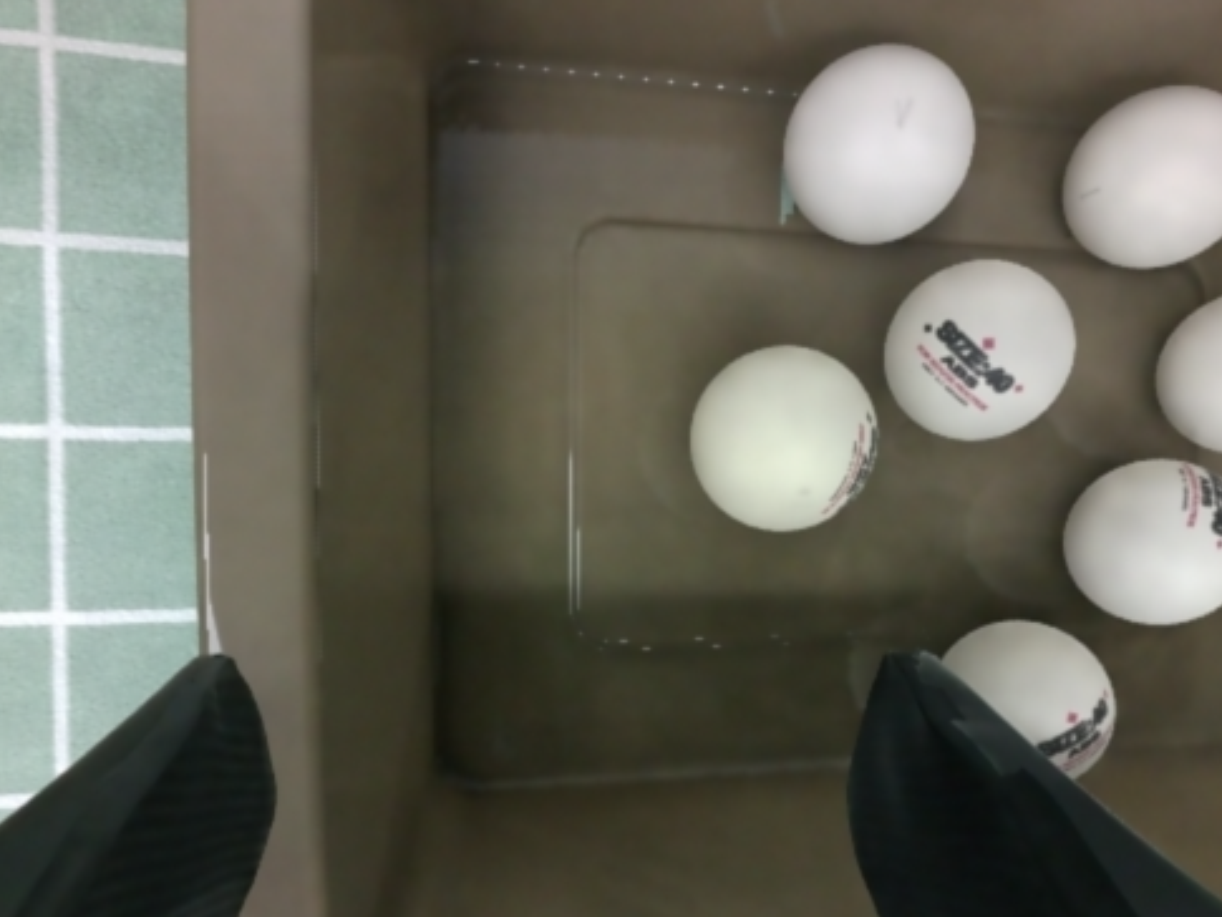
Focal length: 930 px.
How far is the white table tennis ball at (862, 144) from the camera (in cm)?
18.9
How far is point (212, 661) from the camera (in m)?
0.090
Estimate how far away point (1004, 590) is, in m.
0.243
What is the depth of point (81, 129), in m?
0.193
